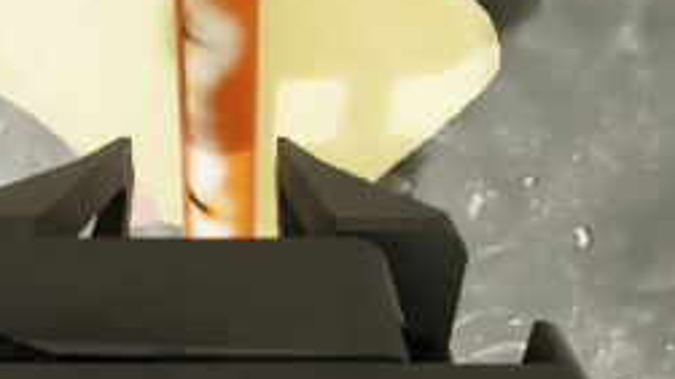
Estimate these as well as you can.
How far is point x=68, y=291 from me, looking through this camera?
=> roughly 3.6 inches
Can you tell how far point x=289, y=71 is from the camera?
=> roughly 8.4 inches
i need the depth for point x=404, y=149
=> roughly 9.5 inches
In this picture, how far from the camera is point x=286, y=100?
=> roughly 8.7 inches
Hey, which is nearer the camera, point x=248, y=364 or point x=130, y=84?
=> point x=248, y=364
I'd like the distance from the camera to point x=90, y=44.
=> roughly 7.6 inches
